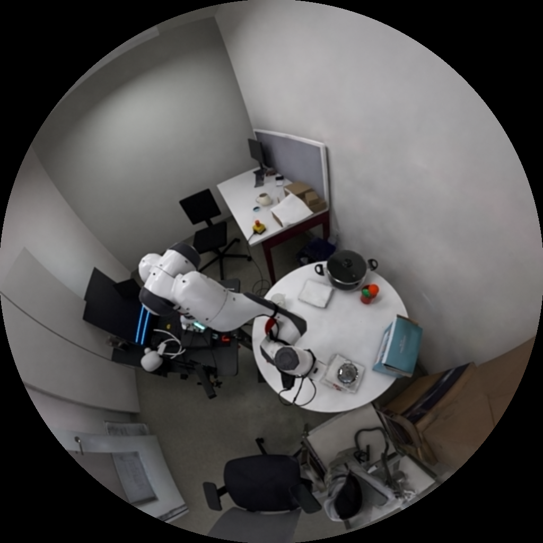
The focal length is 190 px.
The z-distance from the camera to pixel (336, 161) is 114.4 cm.
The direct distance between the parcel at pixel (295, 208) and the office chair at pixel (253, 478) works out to 198.8 cm.
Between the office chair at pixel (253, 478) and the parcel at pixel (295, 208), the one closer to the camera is the office chair.
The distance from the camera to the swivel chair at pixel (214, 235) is 210.2 cm.
